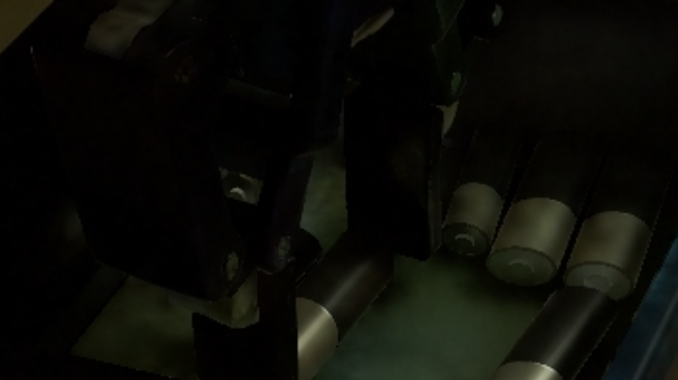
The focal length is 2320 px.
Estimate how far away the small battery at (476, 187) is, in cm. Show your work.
Real size ≈ 1.2 cm
Opposite edges: (457, 181), (504, 197)
Apparent size = √((504 - 457)² + (197 - 181)²) = 50 px
Distance from the camera = focal length × real size / apparent size = 2320 × 1.2 / 50 = 55.7 cm
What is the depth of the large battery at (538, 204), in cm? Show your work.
Real size ≈ 1.6 cm
Opposite edges: (514, 194), (575, 220)
Apparent size = √((575 - 514)² + (220 - 194)²) = 66 px
Distance from the camera = focal length × real size / apparent size = 2320 × 1.6 / 66 = 56.2 cm
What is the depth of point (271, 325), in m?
0.461
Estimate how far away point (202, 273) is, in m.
0.422
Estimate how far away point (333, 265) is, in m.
0.507
